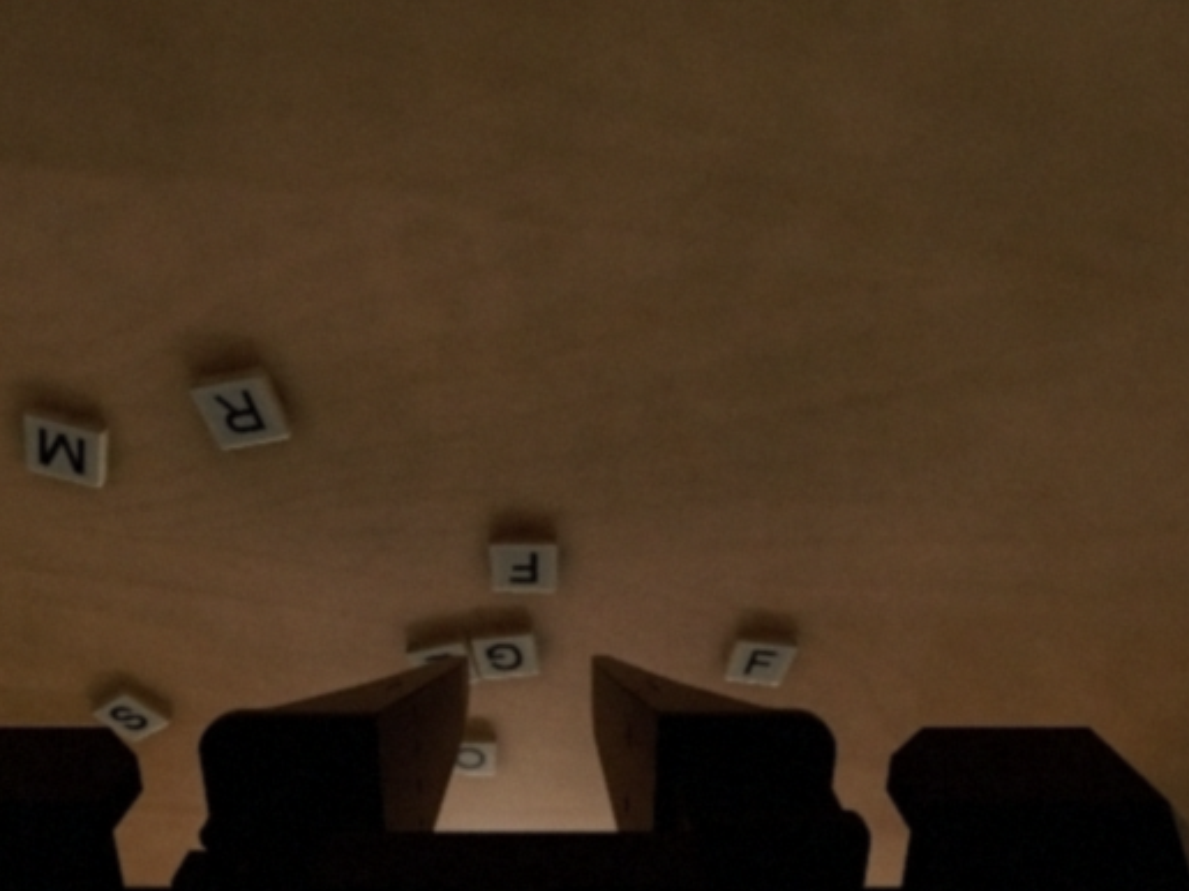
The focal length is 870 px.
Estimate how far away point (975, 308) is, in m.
0.20
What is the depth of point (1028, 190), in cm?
17.9
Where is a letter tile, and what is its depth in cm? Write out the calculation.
Position in the image: (513, 552)
Edge pixels: (489, 562), (556, 562)
Span in the image = 556 - 489 = 67 px
Physical span ≈ 1.8 cm
Distance = focal length × physical span / span in the image = 870 × 1.8 / 67 = 23.4 cm
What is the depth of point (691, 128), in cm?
17.2
